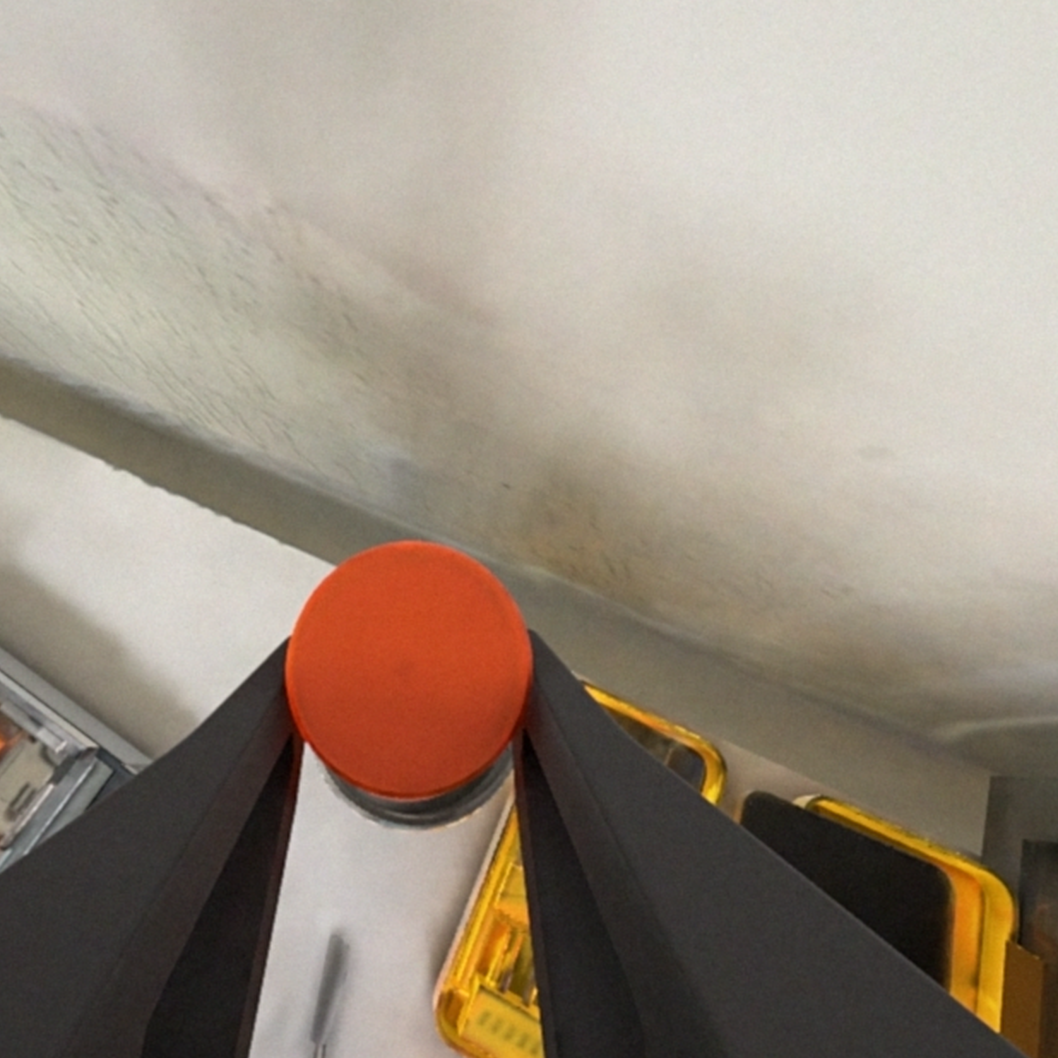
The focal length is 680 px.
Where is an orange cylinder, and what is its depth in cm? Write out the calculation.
Position in the image: (452, 641)
Endpoints: (351, 785), (467, 555)
Apparent size = √((467 − 351)² + (785 − 555)²) = 258 px
Real size ≈ 3.3 cm
Distance from the camera = focal length × real size ÷ apparent size = 680 × 3.3 ÷ 258 = 8.7 cm
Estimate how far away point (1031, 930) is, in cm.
26.7
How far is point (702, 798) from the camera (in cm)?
6.4
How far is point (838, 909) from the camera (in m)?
0.050
